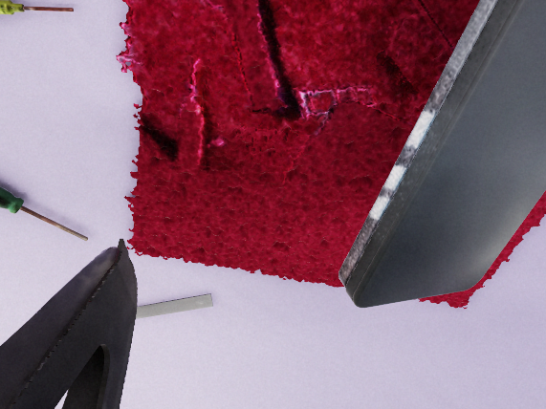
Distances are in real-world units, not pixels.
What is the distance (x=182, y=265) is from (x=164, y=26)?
0.608 feet

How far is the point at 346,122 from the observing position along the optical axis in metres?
0.282

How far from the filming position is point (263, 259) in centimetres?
36.6

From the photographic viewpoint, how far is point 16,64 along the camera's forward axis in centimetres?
27.1

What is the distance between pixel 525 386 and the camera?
0.498 meters

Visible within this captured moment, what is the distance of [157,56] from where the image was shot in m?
0.259

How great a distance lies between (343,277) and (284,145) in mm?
123

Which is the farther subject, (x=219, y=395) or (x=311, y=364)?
(x=219, y=395)

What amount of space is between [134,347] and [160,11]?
31.4 centimetres

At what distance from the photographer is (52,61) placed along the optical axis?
0.269 meters

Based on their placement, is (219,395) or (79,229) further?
(219,395)

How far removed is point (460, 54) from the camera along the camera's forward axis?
5.57 inches

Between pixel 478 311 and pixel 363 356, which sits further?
pixel 363 356

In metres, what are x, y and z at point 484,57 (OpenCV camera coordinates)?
(0.057, -0.040, 0.136)

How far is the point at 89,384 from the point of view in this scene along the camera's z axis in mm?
100

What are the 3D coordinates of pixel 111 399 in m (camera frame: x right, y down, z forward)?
(-0.031, 0.038, 0.101)

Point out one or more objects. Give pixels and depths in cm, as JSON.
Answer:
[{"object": "grey metal blade", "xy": [154, 310], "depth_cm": 41.5}]

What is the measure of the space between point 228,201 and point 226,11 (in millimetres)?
123
